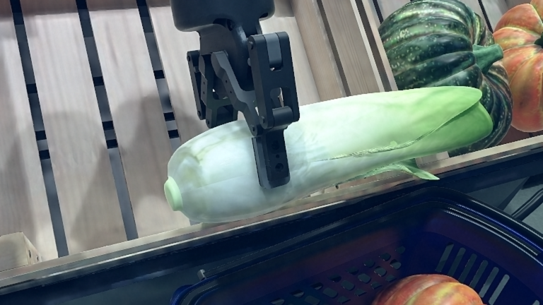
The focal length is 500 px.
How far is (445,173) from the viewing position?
2.203 ft

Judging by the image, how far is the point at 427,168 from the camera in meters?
0.56

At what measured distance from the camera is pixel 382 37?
63.2cm

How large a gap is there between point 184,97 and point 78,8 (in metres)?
0.17

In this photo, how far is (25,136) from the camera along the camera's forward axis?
0.56 meters

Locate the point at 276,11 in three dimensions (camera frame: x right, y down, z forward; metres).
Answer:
(0.007, -0.203, 0.717)

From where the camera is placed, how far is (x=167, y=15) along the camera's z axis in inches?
25.90

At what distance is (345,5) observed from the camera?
1.968 feet

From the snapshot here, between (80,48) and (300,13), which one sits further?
(300,13)

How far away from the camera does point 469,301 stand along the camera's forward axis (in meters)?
0.57

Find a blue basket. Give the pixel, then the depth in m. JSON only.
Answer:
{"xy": [353, 247], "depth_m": 0.605}

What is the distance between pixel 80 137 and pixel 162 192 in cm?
11.5

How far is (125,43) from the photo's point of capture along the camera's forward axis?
62.8 cm

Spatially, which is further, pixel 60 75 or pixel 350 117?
pixel 60 75

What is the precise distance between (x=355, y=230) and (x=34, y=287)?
0.36m

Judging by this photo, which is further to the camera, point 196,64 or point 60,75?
point 60,75

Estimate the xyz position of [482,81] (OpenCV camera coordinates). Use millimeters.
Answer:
(249, -84, 587)

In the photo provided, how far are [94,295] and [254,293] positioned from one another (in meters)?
0.22
